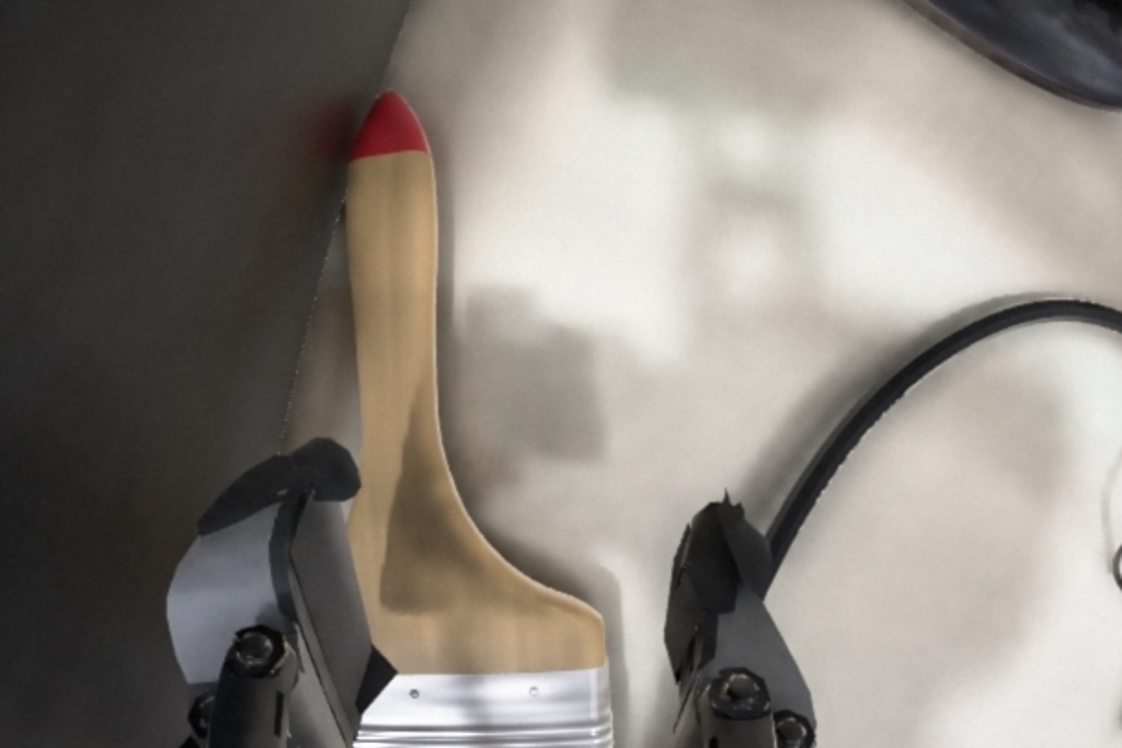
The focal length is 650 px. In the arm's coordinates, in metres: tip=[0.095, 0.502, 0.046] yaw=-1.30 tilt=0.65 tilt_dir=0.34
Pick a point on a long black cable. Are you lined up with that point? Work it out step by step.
Long black cable: pixel (1029, 315)
Spot straight below the gripper: (531, 506)
Gap right in the picture ≈ 0.149 m
Gap up in the picture ≈ 0.057 m
Picture right, in the arm's axes = (cos(yaw), sin(yaw)) = (cos(-1.30), sin(-1.30)) = (0.267, -0.964)
Picture up, in the arm's axes = (-sin(yaw), cos(yaw)) = (0.964, 0.267)
Move = gap right * picture right + gap up * picture up = 0.149 * (0.267, -0.964) + 0.057 * (0.964, 0.267) = (0.095, -0.128) m
Goal = tip + move = (0.095, 0.502) + (0.095, -0.128) = (0.190, 0.374) m
Length of the move = sqrt(0.095^2 + (-0.128)^2) = 0.159 m
Lined up (within 0.02 m)? 0.159 >= 0.02, so no
